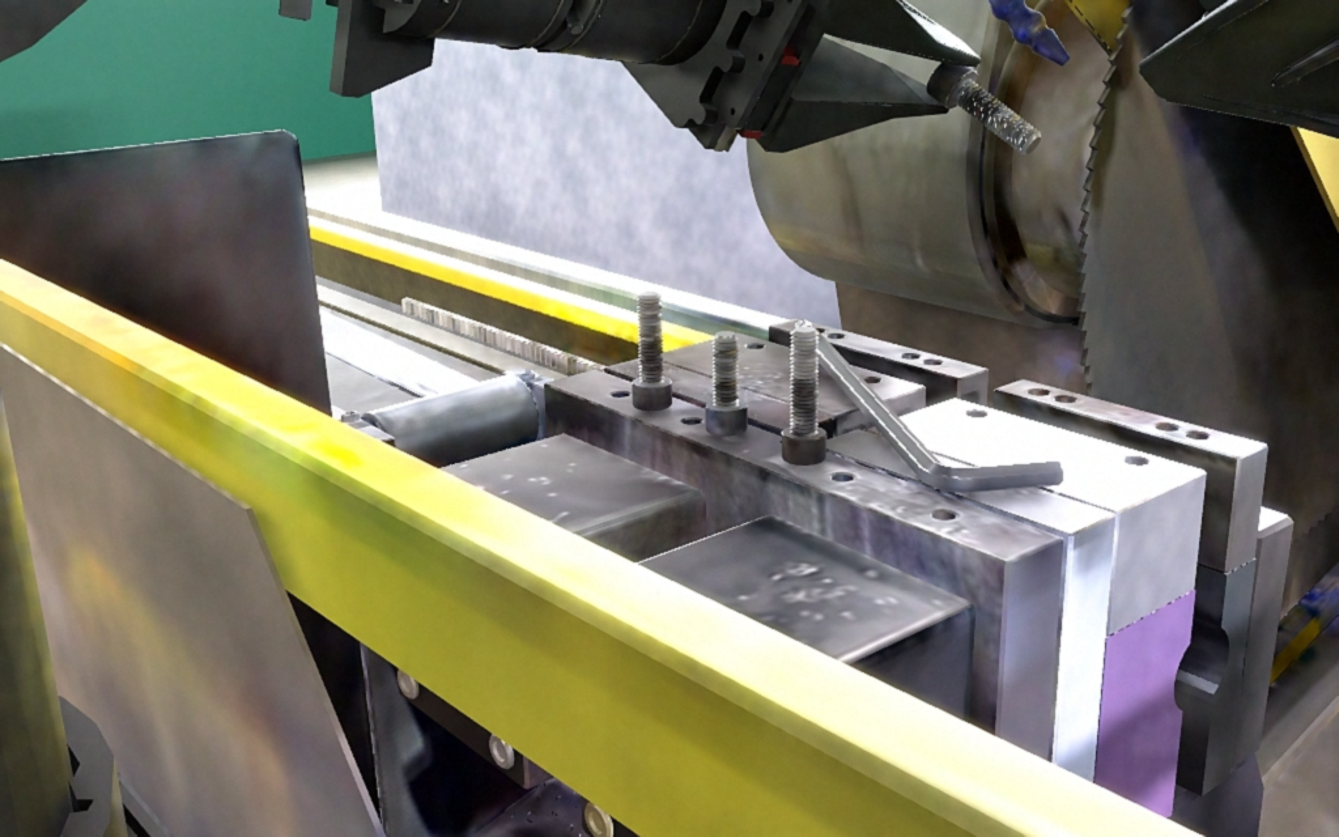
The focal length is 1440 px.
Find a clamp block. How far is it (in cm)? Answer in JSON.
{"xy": [1135, 729], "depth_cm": 50.1}
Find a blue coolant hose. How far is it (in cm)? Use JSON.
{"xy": [1028, 32], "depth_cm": 64.5}
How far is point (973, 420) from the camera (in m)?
0.545
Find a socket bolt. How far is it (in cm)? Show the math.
Position in the image: (946, 90)
Edges: (933, 72), (1040, 138)
Size in pixels = sqrt((1040 - 933)^2 + (138 - 72)^2) = 126 px
Physical size: about 4.4 cm
Depth = focal length * physical size / size in pixels = 1440 * 4.4 / 126 = 50.3 cm
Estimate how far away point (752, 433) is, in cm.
53.7
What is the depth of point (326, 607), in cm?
29.7
